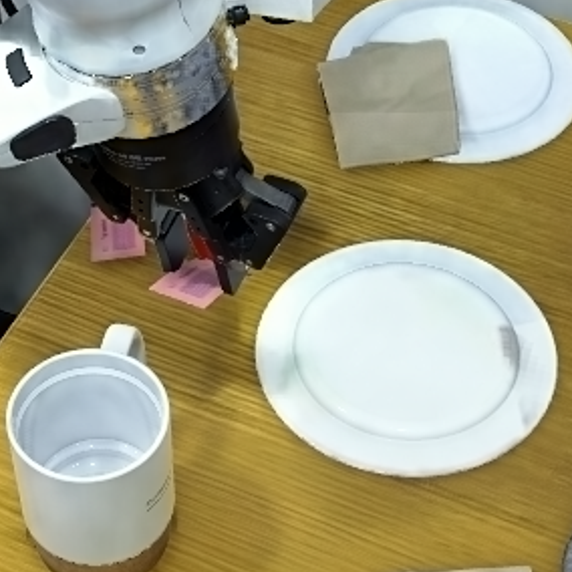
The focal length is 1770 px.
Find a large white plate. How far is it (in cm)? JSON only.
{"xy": [387, 385], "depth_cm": 108.8}
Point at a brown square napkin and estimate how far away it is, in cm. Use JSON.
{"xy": [395, 113], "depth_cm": 125.2}
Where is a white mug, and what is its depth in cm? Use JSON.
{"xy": [69, 456], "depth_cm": 102.5}
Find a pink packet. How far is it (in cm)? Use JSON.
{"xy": [196, 282], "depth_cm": 97.7}
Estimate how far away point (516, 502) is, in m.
1.041
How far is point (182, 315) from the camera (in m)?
1.145
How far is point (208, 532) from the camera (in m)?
1.029
